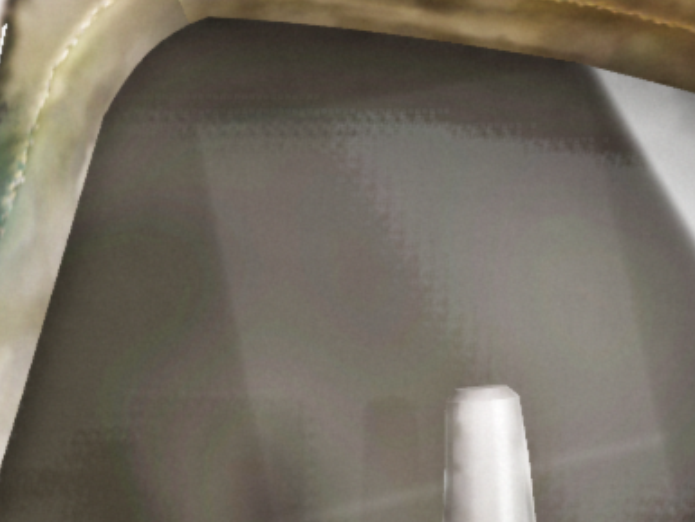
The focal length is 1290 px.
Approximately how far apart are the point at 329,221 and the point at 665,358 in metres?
0.050

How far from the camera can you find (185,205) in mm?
172

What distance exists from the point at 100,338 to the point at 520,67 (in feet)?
0.223

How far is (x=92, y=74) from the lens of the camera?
0.540 ft

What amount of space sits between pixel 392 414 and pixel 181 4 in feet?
0.197

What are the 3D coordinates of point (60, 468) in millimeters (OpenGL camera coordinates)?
(-37, -26, -166)

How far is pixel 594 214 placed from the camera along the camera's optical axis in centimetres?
17.8

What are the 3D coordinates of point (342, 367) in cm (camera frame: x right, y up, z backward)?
(-0.1, -1.4, -17.2)

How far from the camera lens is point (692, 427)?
0.176 meters

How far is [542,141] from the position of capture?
0.179 m

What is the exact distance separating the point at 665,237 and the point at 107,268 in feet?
0.250

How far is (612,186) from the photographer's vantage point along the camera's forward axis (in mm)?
179

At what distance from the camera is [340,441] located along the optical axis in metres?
0.170

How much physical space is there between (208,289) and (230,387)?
0.013 metres

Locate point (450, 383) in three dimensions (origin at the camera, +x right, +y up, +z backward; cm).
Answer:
(1.4, -1.7, -17.3)

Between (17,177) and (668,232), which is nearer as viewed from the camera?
(17,177)

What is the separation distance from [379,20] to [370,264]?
0.033m

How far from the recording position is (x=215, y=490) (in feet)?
0.550

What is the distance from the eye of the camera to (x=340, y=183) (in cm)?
17.5
